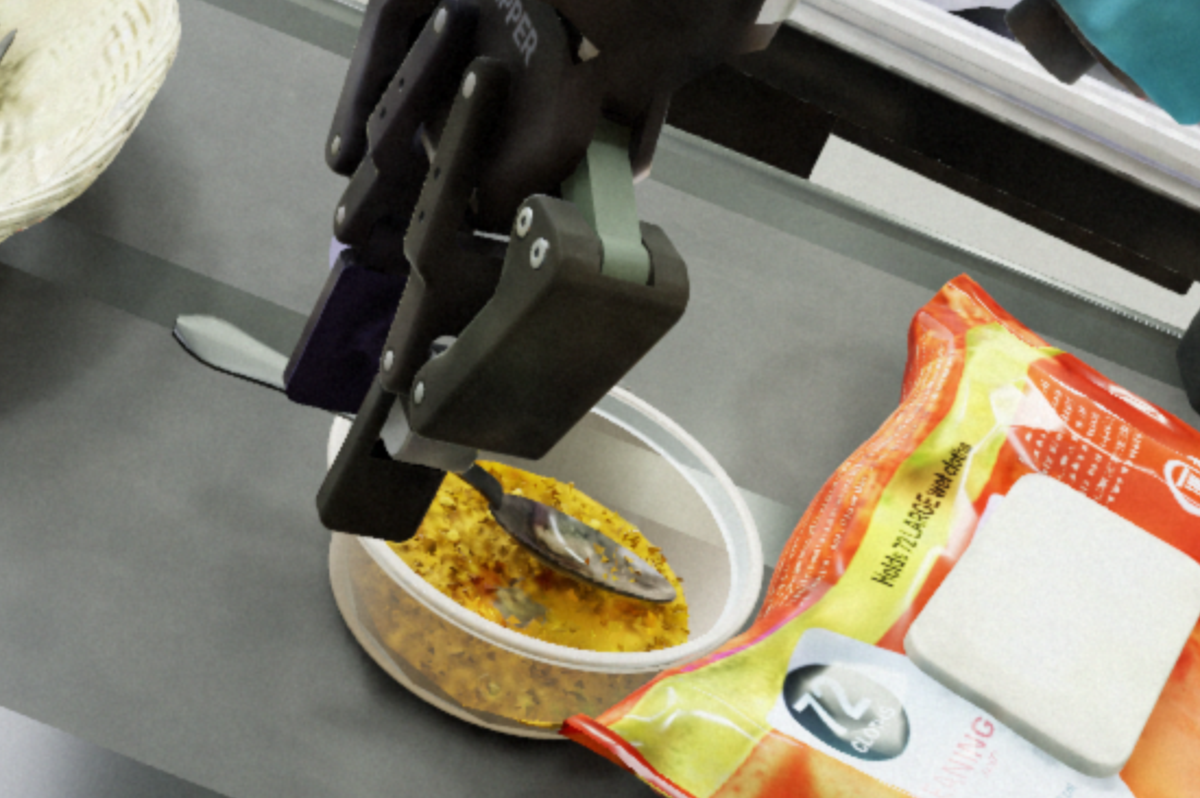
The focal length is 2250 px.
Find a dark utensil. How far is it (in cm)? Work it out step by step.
Position in the image: (568, 535)
Opposite edges: (488, 502), (669, 602)
Apparent size = sqrt((669 - 488)**2 + (602 - 502)**2) = 207 px
Actual size ~ 5.6 cm
Depth = focal length * actual size / apparent size = 2250 * 5.6 / 207 = 60.9 cm
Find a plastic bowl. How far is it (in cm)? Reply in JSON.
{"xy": [463, 661], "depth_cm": 54.9}
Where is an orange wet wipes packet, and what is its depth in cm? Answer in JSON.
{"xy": [1065, 642], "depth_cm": 58.8}
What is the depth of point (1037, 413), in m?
0.673
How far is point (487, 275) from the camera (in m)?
0.431
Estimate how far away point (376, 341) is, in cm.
49.1
